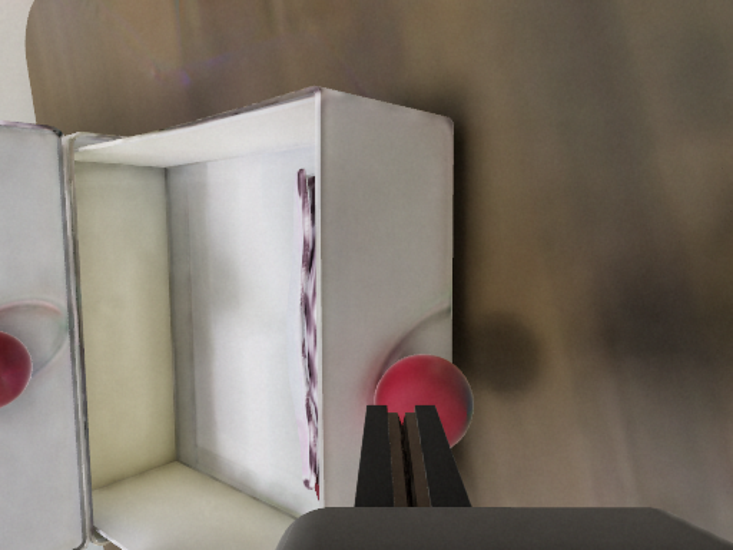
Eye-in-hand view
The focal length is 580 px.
Compared with the fingertips, point (172,506) sits off to the side by 10.2 centimetres to the left.
The approach-axis offset between the TCP and point (172,506) is 14.3 centimetres.
The side of the gripper that point (576,446) is on is the right.
Relative to my fingers, point (468,55) is on my right.
